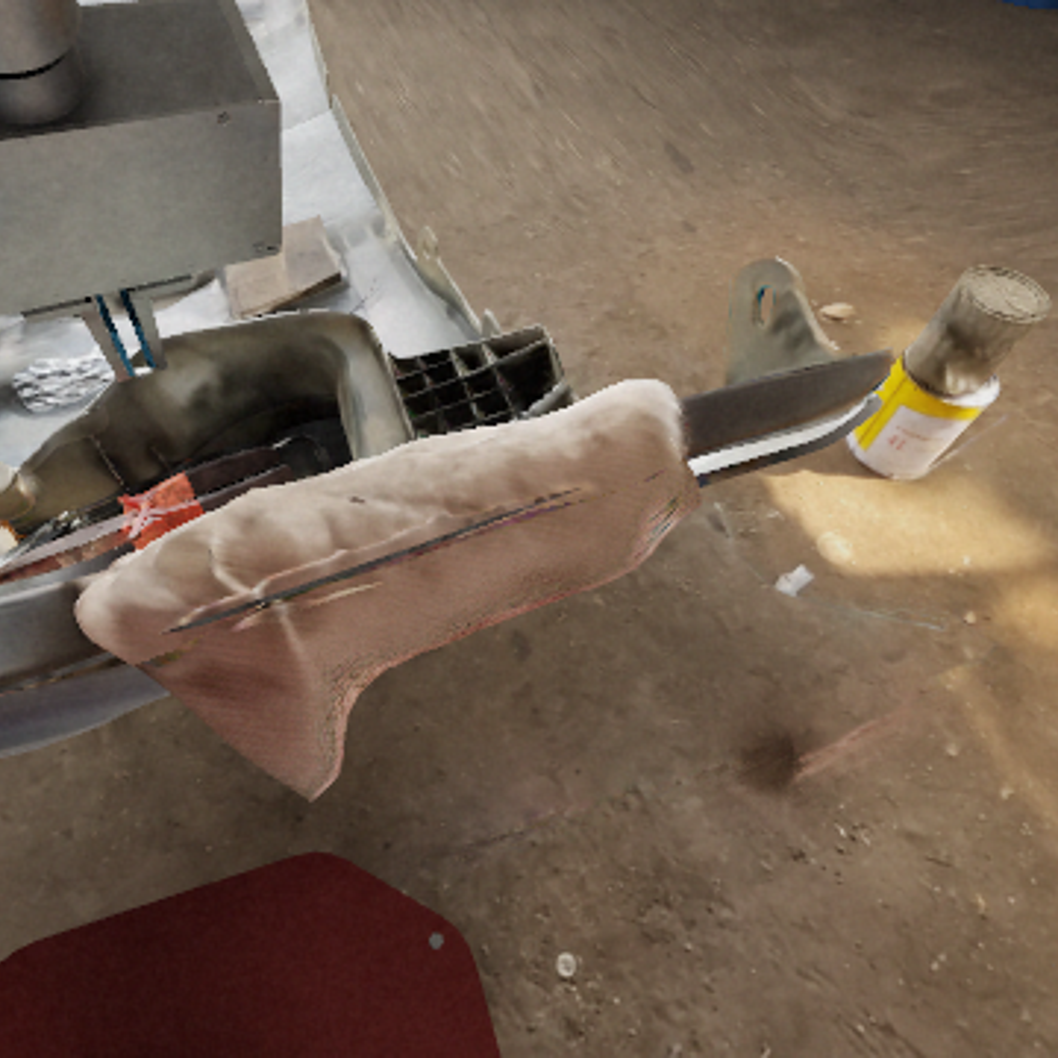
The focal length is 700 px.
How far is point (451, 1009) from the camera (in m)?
0.616
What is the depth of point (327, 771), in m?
0.157
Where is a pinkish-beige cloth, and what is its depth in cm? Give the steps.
Pixel: (618, 459)
Edges: (182, 703), (628, 382)
Apparent span = sqrt((628 - 182)^2 + (703 - 382)^2) = 550 px
True span: about 11.1 cm
Distance = focal length * true span / apparent span = 700 * 11.1 / 550 = 14.1 cm
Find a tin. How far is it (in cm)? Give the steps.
Pixel: (974, 310)
Edges: (943, 301), (1007, 357)
Apparent span = sqrt((1007 - 943)^2 + (357 - 301)^2) = 85 px
True span: about 13.7 cm
Distance = focal length * true span / apparent span = 700 * 13.7 / 85 = 112.8 cm
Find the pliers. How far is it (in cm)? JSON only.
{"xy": [174, 509], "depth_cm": 41.5}
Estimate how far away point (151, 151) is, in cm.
22.5
